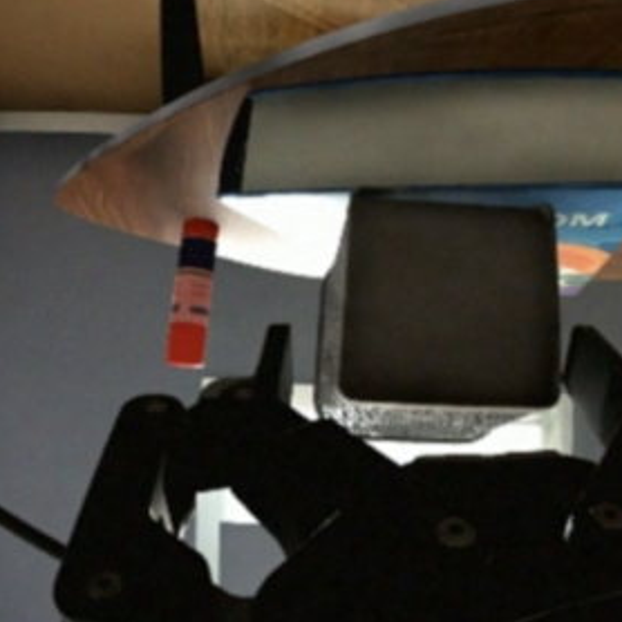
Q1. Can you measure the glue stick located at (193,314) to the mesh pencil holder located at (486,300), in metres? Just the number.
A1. 0.238

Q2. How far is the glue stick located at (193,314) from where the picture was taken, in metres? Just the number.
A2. 0.368

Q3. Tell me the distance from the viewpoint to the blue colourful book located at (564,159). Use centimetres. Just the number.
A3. 16.6

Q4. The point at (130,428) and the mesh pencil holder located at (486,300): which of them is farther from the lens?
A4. mesh pencil holder located at (486,300)

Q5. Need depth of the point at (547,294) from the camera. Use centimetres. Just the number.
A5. 17.5

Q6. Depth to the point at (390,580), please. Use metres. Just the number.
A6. 0.070

